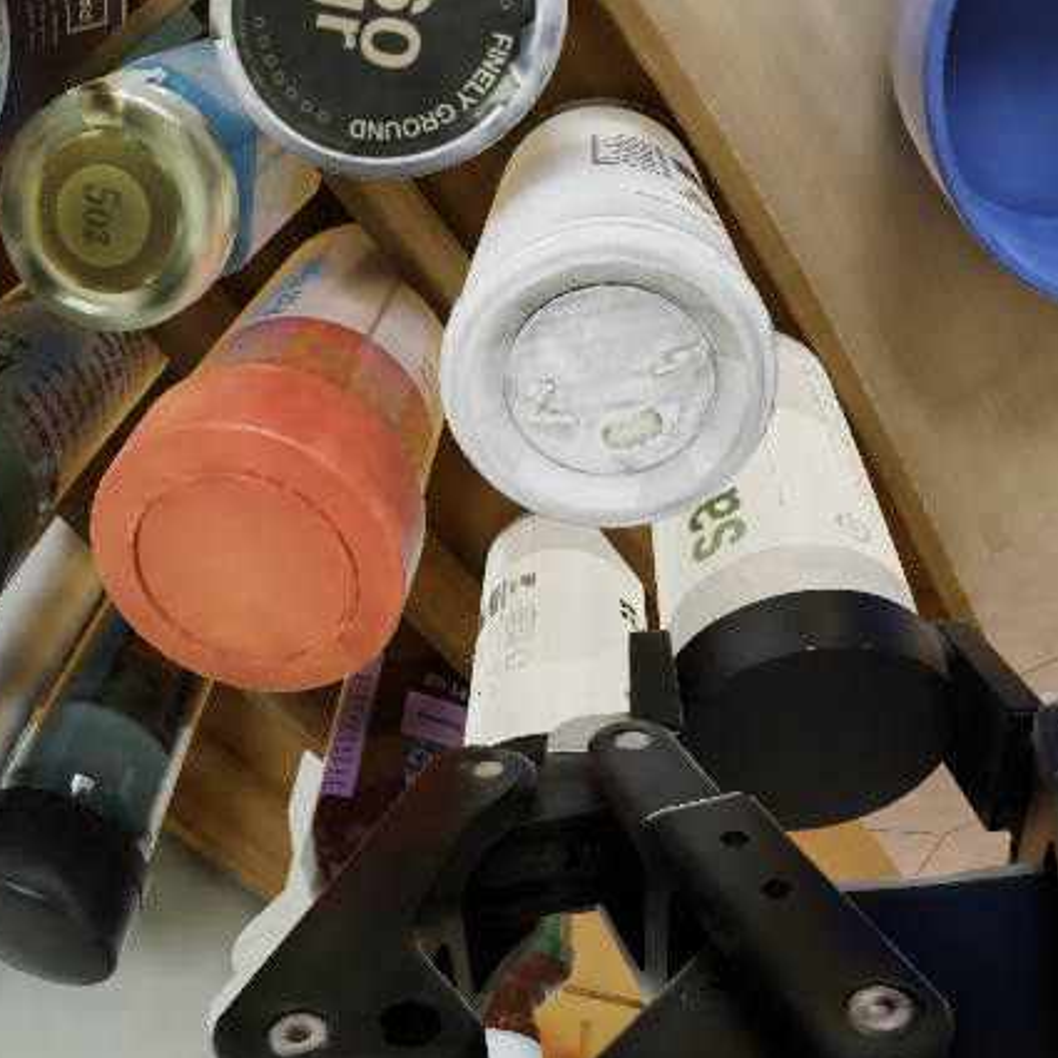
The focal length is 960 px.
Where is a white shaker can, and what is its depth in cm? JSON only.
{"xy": [576, 402], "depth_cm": 13.9}
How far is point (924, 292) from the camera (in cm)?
24.8
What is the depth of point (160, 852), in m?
0.300
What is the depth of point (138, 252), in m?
0.152
